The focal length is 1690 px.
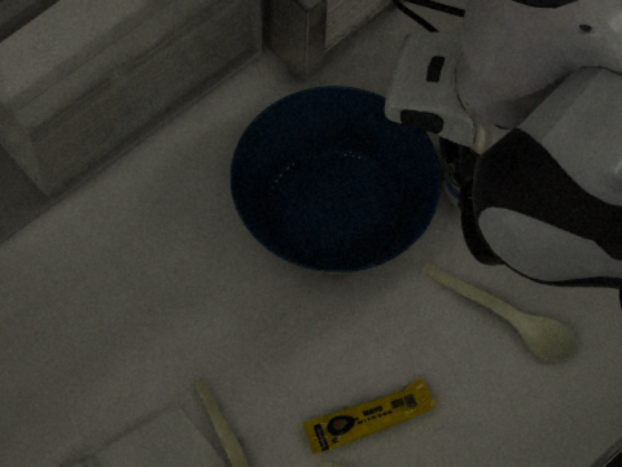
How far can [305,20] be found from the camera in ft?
4.71

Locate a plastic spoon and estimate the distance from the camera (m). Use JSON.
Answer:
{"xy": [541, 328], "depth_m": 1.421}

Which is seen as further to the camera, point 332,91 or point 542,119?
point 332,91

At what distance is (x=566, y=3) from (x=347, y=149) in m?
0.52

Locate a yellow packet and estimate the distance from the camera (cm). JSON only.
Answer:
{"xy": [379, 418], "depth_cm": 137.6}

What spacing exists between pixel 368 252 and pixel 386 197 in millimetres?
55

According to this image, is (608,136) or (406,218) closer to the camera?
(608,136)

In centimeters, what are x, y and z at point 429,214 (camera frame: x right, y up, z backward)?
(9.8, 1.6, -139.7)

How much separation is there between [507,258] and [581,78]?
0.385ft

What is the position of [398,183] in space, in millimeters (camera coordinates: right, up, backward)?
(76, 43, -1469)

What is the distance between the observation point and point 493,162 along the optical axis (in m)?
0.99

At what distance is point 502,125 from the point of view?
3.600 feet

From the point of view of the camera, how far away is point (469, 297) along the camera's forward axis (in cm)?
142.8

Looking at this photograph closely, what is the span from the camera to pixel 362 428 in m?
1.37

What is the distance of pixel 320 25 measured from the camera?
146.4cm

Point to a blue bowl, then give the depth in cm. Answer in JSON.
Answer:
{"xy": [384, 193], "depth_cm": 147.1}

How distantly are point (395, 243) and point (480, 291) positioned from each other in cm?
8.2

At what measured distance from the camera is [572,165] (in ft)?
3.19

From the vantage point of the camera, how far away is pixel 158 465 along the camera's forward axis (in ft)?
4.47

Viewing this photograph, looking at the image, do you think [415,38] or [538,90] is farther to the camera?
[415,38]
